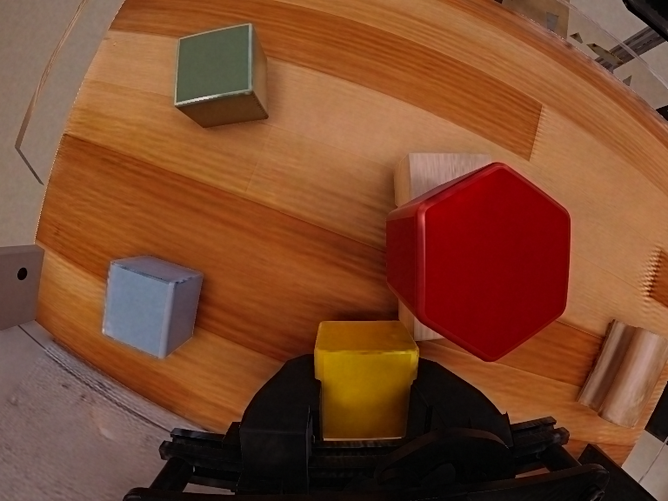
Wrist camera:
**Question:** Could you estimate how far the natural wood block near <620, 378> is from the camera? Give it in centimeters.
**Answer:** 11.5 cm

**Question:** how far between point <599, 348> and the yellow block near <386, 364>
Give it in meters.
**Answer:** 0.137 m

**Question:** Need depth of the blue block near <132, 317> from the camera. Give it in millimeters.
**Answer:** 107 mm

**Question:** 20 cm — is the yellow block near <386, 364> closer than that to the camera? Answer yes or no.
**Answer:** yes

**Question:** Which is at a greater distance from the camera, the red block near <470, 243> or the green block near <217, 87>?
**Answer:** the green block

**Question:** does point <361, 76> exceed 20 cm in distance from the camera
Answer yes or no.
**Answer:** no

